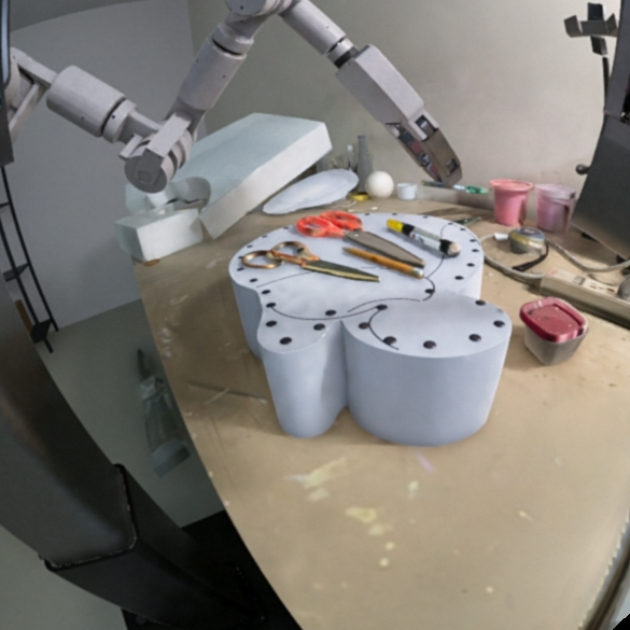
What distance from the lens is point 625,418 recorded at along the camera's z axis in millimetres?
206

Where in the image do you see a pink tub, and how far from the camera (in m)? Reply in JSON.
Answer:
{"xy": [509, 213], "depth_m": 0.667}

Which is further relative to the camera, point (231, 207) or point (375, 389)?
point (231, 207)

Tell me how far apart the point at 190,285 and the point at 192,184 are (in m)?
0.53

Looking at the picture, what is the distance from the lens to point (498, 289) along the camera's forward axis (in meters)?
0.45

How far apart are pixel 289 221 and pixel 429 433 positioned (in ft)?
2.67

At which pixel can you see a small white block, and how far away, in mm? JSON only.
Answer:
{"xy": [168, 233], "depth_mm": 797}

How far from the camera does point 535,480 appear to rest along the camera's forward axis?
0.20m

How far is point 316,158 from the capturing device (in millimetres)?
953

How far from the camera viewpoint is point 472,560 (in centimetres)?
15.9

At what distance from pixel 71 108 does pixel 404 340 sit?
604 mm

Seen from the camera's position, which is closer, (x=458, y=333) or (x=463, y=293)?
(x=458, y=333)

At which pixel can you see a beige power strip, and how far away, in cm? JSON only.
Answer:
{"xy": [560, 280], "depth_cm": 38.4}

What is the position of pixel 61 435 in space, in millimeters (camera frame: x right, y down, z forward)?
(-232, 122, 227)

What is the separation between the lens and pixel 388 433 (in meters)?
0.26

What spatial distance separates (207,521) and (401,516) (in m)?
0.79

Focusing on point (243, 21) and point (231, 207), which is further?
point (231, 207)

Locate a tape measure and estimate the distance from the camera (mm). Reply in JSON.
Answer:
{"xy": [534, 246], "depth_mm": 518}

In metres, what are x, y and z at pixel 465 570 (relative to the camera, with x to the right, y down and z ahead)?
(0.100, 0.170, 0.154)

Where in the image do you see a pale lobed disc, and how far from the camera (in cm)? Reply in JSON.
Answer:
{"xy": [457, 369], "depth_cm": 20.5}

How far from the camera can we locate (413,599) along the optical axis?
145 mm

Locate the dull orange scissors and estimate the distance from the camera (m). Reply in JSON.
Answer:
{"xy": [343, 269], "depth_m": 0.330}

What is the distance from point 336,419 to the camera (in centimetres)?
29.3
